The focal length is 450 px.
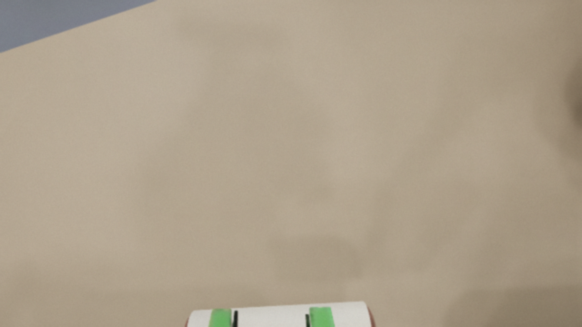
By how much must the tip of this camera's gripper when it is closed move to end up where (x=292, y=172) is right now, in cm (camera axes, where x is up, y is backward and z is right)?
(5.1, -20.9, 0.7)

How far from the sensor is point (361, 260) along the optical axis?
0.34 metres

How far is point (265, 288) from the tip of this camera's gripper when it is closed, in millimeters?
191

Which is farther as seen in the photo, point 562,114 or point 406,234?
point 562,114

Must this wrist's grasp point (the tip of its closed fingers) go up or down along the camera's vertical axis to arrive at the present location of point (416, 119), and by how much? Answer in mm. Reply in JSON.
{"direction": "up", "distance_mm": 94}

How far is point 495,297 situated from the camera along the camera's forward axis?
0.34 m

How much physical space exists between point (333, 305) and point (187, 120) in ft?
0.64

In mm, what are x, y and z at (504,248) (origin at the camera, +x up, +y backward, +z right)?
(-66, -350, 166)

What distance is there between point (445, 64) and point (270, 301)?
24.4 centimetres

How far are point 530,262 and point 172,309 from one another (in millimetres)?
275

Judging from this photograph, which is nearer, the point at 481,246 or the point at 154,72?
the point at 481,246

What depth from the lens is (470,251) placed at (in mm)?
349

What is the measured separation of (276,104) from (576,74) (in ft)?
0.85

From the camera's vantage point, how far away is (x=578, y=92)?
383mm

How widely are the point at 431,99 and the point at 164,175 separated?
0.750 feet

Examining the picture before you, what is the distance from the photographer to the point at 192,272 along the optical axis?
0.34 m

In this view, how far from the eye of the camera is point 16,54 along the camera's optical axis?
37.9cm

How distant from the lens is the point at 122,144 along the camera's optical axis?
362 mm

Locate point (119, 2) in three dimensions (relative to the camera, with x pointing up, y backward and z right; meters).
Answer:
(0.500, -1.394, -0.531)

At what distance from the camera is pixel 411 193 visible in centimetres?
35.8

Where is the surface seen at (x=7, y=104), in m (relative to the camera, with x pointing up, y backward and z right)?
(0.048, -0.368, -0.231)

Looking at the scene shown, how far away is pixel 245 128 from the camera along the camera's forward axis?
1.207 feet

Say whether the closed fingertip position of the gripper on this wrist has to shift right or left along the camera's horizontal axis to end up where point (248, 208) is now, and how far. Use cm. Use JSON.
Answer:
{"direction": "left", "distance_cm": 2.7}

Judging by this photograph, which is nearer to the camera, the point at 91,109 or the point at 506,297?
the point at 506,297

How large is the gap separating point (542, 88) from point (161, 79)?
1.057ft
